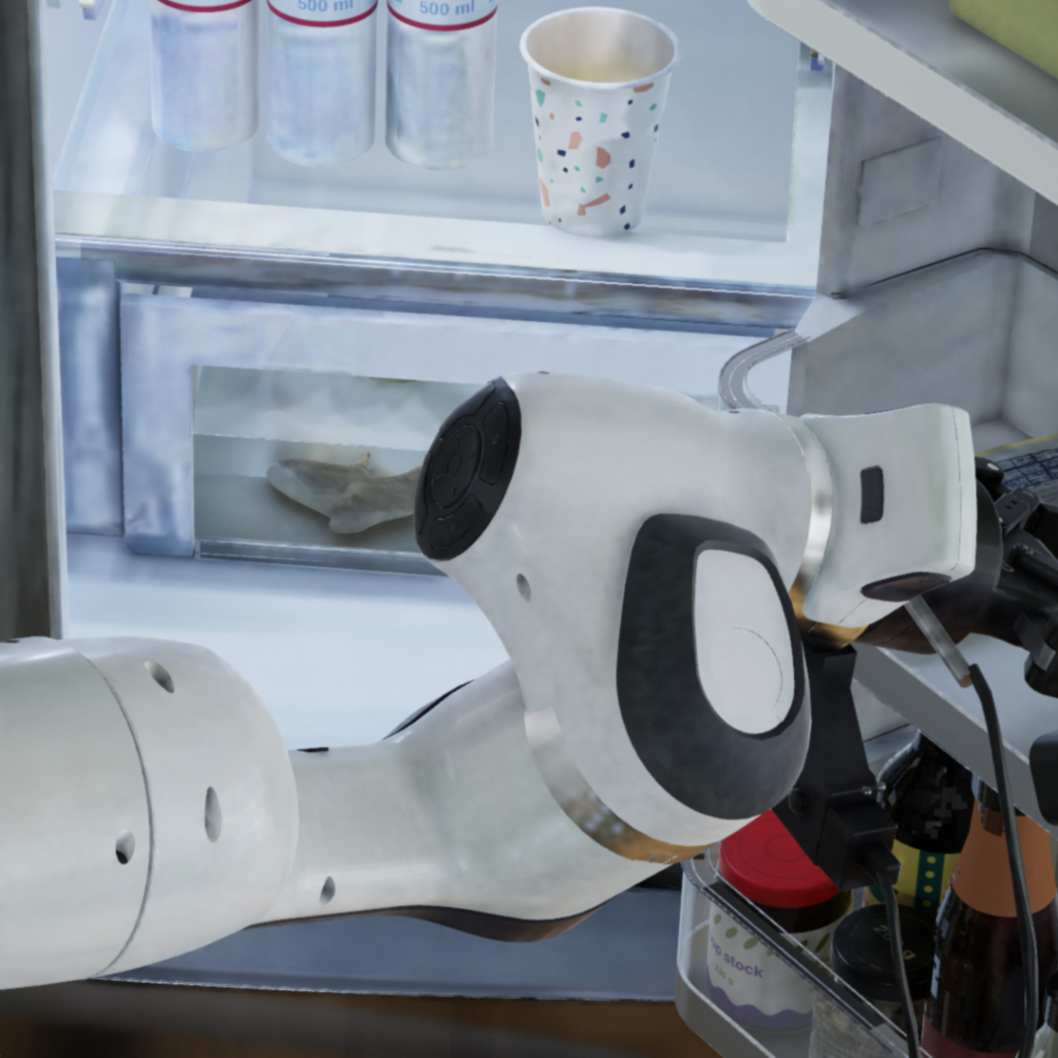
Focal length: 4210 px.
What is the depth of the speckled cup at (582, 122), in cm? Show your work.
Physical size ~ 12.7 cm
Edges: (557, 229), (610, 7)
Size in pixels = sqrt((610 - 557)**2 + (229 - 7)**2) = 228 px
Distance from the camera = focal length * physical size / size in pixels = 4210 * 12.7 / 228 = 234.5 cm
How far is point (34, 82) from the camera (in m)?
2.024
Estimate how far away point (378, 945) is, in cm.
222.9
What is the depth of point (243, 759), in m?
1.340
